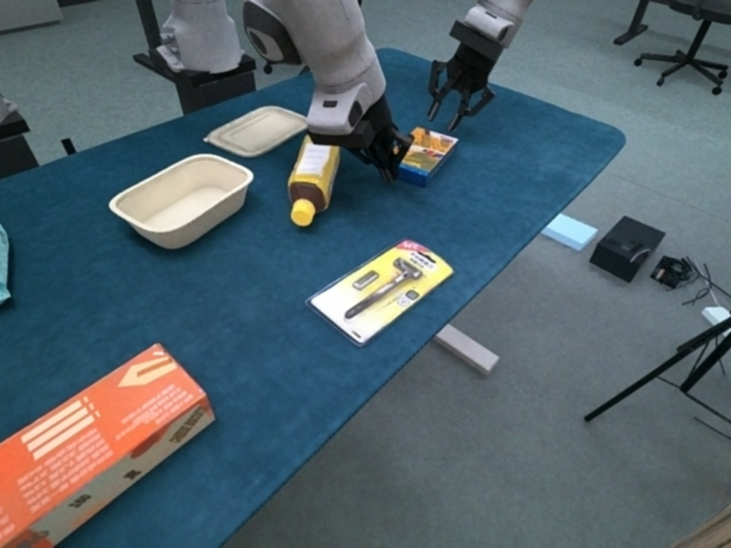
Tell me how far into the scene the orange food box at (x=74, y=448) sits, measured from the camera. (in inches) 16 inches.
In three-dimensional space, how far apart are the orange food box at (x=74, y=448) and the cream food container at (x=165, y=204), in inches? 16 inches.
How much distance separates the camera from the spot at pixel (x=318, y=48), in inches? 22 inches.
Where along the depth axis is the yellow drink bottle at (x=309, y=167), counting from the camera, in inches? 29 inches.
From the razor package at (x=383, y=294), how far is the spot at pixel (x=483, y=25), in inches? 19 inches.
